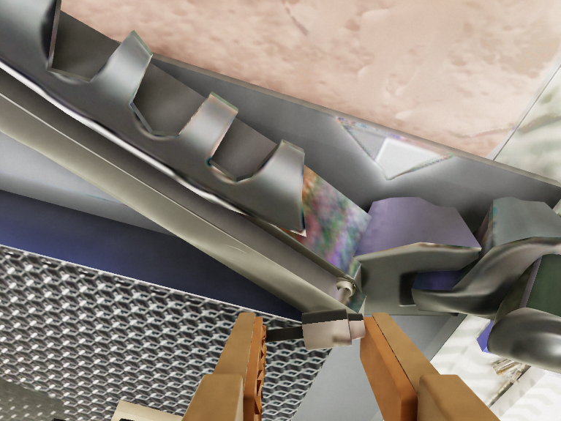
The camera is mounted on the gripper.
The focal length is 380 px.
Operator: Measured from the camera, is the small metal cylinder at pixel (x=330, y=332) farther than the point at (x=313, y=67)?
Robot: nope
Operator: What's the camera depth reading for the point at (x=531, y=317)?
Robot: 11.8 centimetres
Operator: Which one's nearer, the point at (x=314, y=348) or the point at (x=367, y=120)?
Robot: the point at (x=314, y=348)
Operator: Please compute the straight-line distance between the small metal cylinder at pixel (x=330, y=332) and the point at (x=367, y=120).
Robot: 10.6 centimetres
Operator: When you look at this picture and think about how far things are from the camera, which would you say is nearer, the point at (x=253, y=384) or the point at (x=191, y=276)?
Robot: the point at (x=253, y=384)
